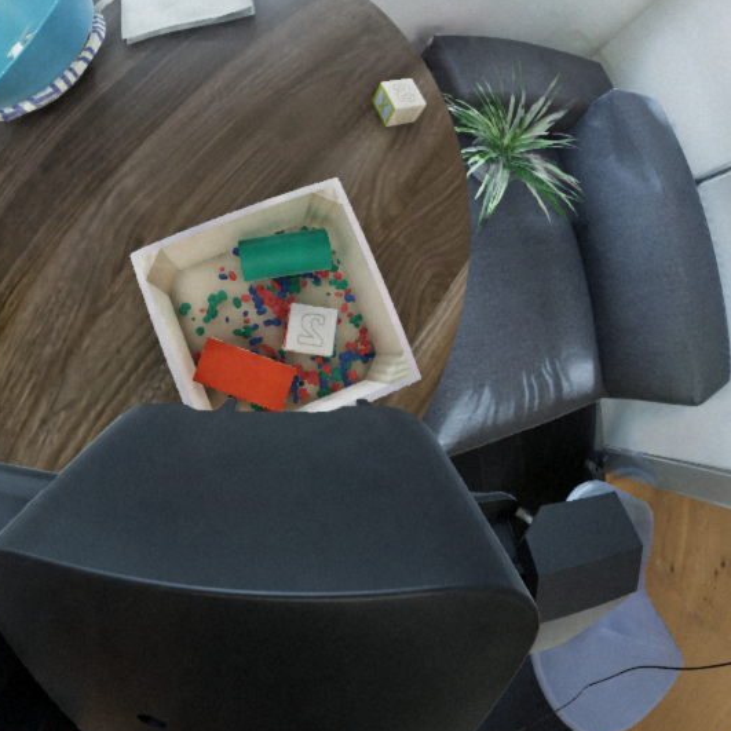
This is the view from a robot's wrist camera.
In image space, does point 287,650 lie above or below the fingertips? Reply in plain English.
In the picture, point 287,650 is below the fingertips.
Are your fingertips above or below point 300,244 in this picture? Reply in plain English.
The fingertips appear below point 300,244 in the picture.
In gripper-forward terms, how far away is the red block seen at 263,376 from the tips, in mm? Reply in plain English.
Projected onto the approach axis, the distance from the fingertips to the red block seen at 263,376 comes to 75 mm.
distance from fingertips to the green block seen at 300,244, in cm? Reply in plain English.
The straight-line distance between the gripper tips and the green block seen at 300,244 is 12.9 cm.
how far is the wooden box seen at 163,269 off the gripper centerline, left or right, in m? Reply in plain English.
Relative to the jaws, the side-to-side position of the wooden box seen at 163,269 is 0.087 m to the left.
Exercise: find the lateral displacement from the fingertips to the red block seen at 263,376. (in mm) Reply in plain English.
Seen from the wrist camera, the red block seen at 263,376 is offset from the fingertips by 24 mm to the left.
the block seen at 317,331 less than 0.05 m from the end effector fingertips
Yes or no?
No.
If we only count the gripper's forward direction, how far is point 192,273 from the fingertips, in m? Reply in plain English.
To be level with point 192,273, the gripper must still advance 0.135 m.
